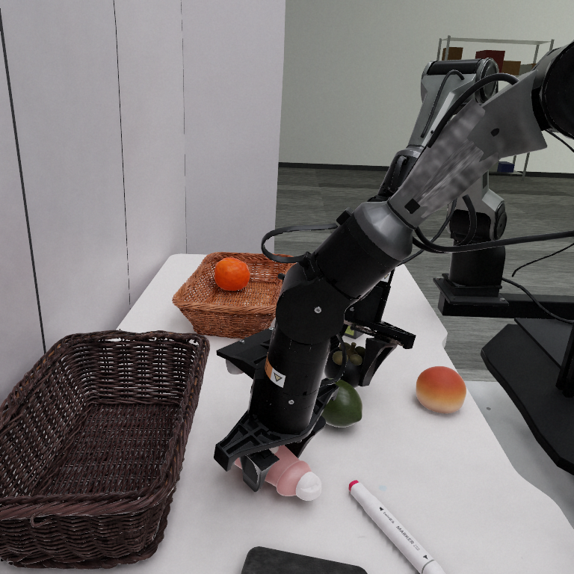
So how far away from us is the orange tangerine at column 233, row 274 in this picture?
98.3cm.
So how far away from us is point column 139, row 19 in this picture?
94.5cm.
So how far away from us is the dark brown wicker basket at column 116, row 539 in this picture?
42.0cm.
